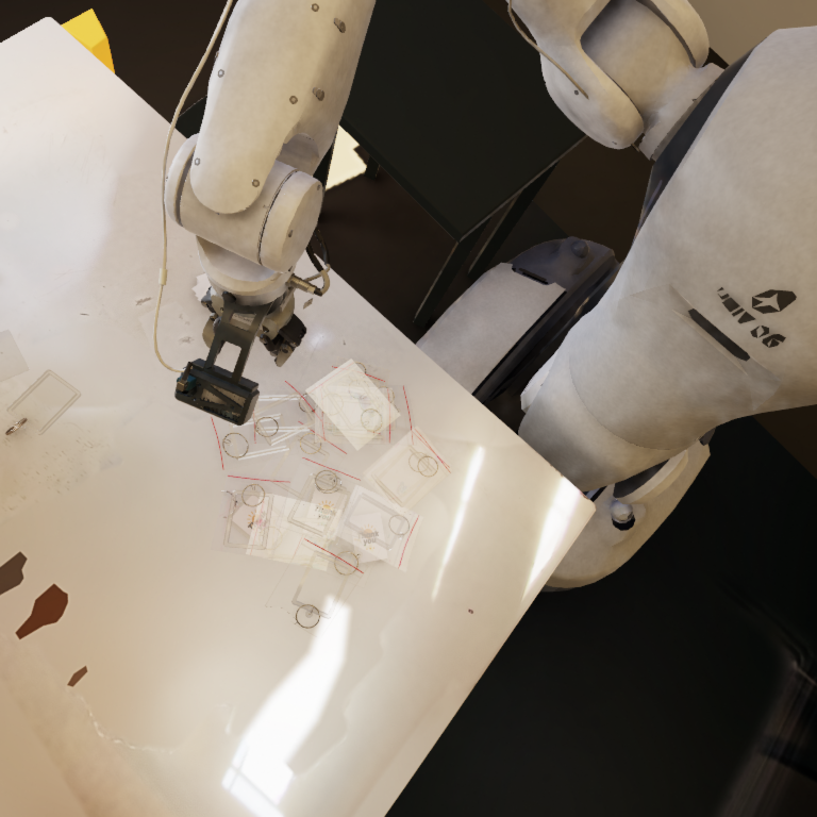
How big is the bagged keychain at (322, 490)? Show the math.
Real size: about 8.2 cm
Edge pixels: (308, 531), (332, 464)
Size in pixels = sqrt((332 - 308)^2 + (531 - 464)^2) = 71 px
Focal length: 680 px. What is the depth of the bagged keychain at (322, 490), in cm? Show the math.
Depth = focal length * real size / size in pixels = 680 * 8.2 / 71 = 78.5 cm
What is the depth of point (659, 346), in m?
0.732
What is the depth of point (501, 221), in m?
1.567
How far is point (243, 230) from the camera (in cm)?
49.2
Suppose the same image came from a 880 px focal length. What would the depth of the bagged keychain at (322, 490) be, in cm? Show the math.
Depth = focal length * real size / size in pixels = 880 * 8.2 / 71 = 101.6 cm
